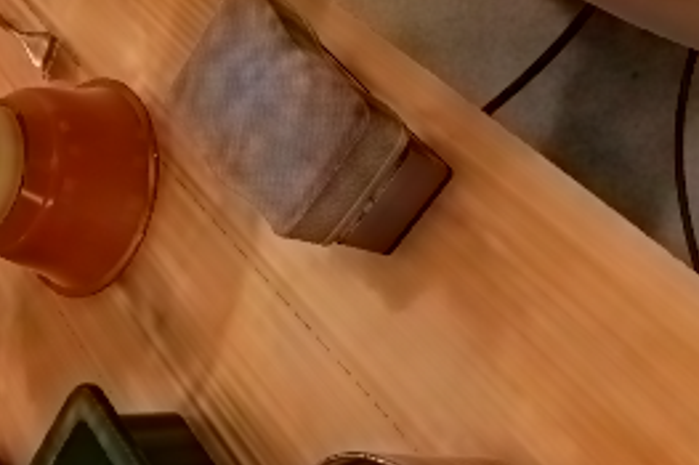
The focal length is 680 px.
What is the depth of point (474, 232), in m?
0.324
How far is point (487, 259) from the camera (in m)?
0.320
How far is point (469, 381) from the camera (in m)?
0.322
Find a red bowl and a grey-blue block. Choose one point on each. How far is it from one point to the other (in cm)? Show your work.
Red bowl: at (102, 160), depth: about 43.4 cm
Grey-blue block: at (267, 70), depth: about 30.0 cm
Difference across the image: about 13.4 cm
Depth difference = 43.4 - 30.0 = 13.4 cm
Straight-line distance = sqrt(difference across the image^2 + depth difference^2) = sqrt(13.4^2 + 13.4^2) = 19.0 cm
